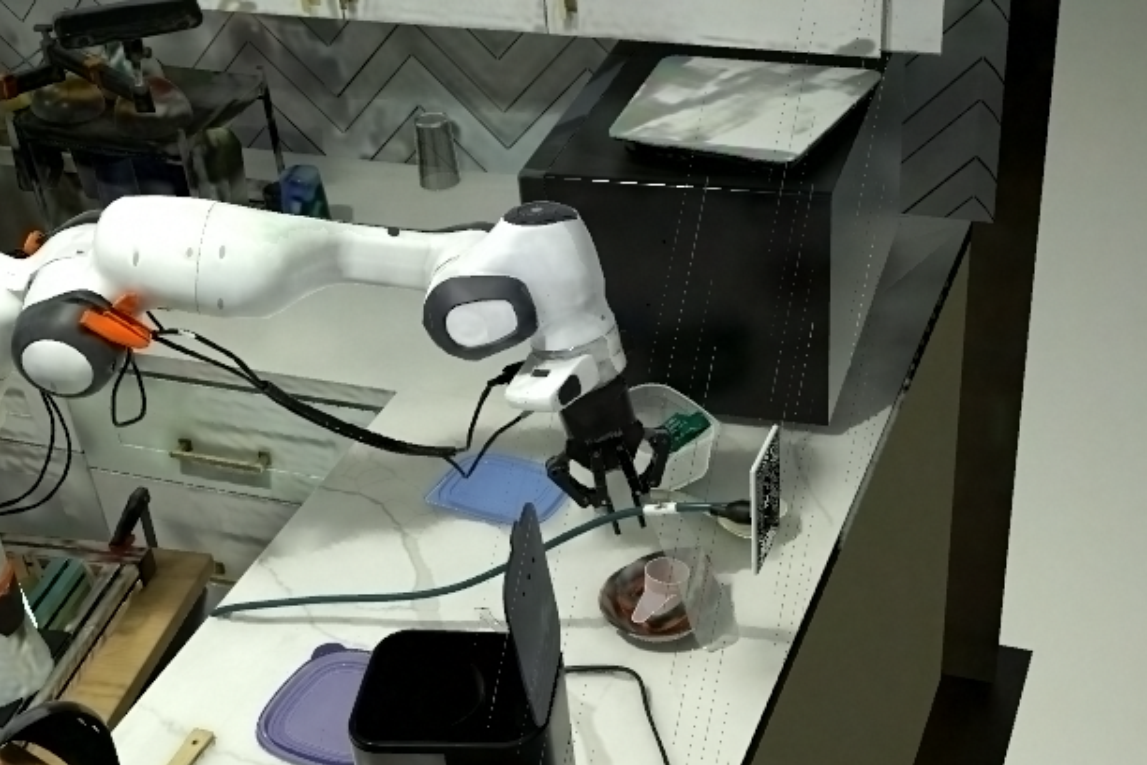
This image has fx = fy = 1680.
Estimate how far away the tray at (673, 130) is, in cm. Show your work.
True span ~ 25.9 cm
Edges: (626, 107), (839, 123)
Apparent span = sqrt((839 - 626)**2 + (123 - 107)**2) = 214 px
Depth = focal length * true span / apparent span = 1680 * 25.9 / 214 = 203.3 cm
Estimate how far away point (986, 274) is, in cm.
254.9
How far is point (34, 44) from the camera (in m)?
2.912
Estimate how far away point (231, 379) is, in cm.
232.2
